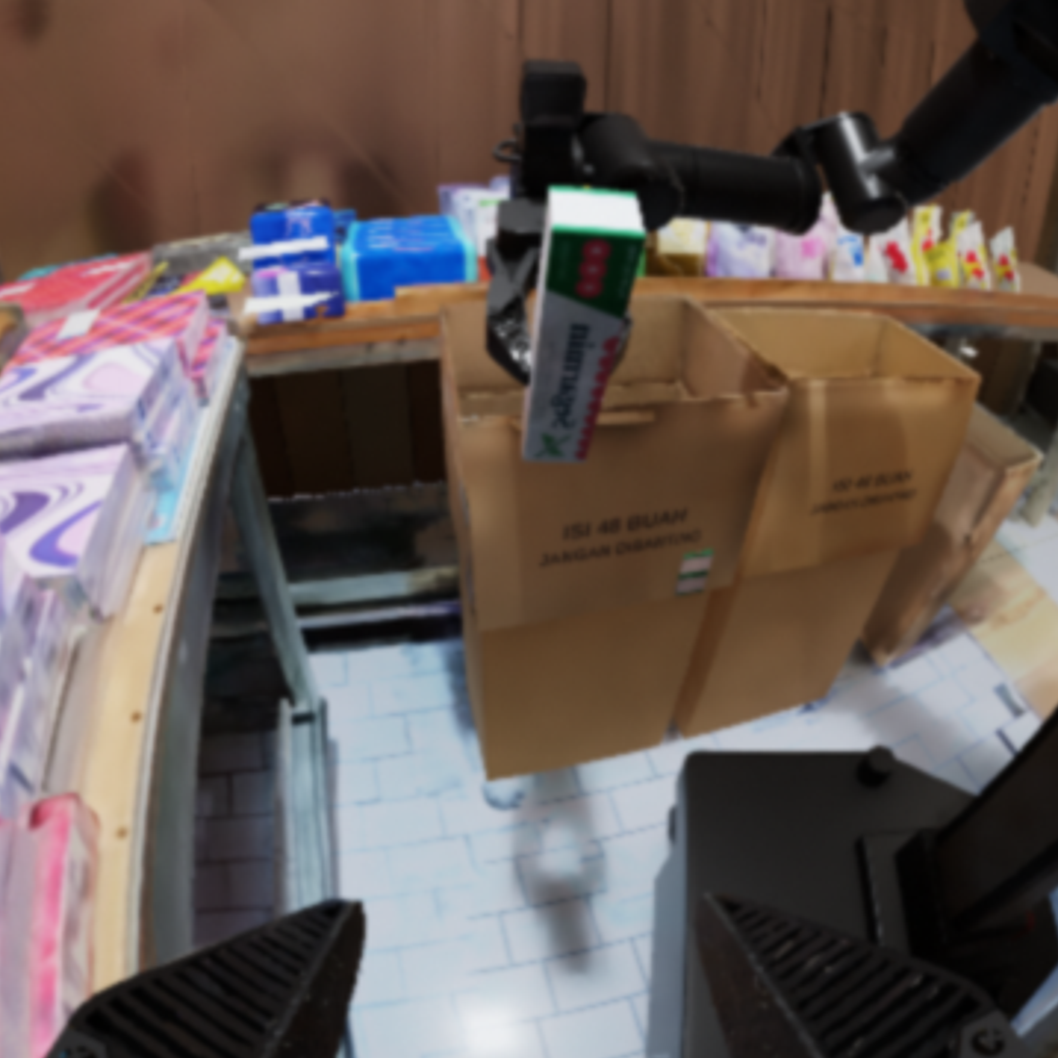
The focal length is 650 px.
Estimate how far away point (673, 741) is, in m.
1.198
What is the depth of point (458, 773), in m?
1.138
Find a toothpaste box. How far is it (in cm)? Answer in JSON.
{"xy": [573, 396], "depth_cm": 38.0}
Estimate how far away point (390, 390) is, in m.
1.754
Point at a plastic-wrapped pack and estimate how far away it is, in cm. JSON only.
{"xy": [160, 452], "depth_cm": 51.6}
